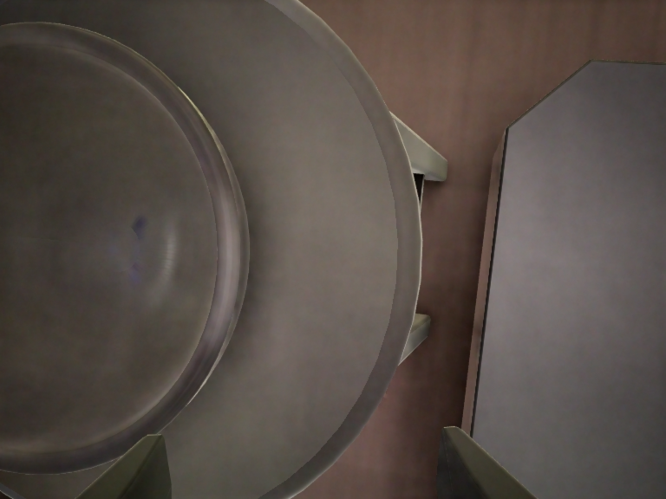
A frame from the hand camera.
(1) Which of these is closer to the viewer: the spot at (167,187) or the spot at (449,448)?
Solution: spot at (449,448)
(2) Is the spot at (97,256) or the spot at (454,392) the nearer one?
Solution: spot at (97,256)
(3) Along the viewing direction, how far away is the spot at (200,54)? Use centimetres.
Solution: 24.6
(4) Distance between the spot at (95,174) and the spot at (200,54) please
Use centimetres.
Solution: 6.4
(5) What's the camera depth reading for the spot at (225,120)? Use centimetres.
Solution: 24.4
